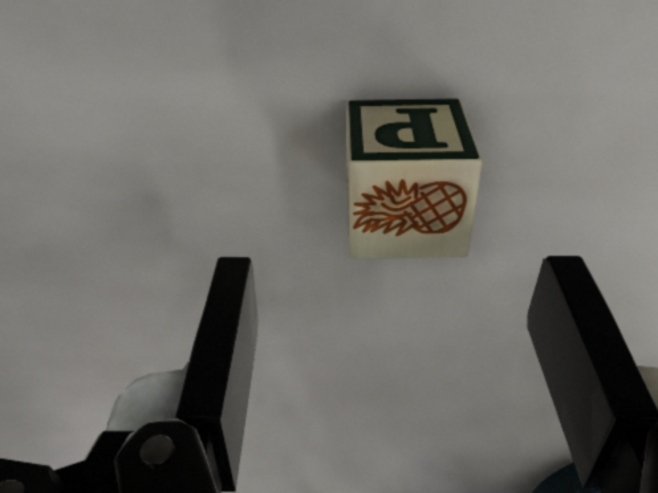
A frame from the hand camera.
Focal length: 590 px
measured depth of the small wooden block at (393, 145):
13.5 cm
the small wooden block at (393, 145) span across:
3.0 cm
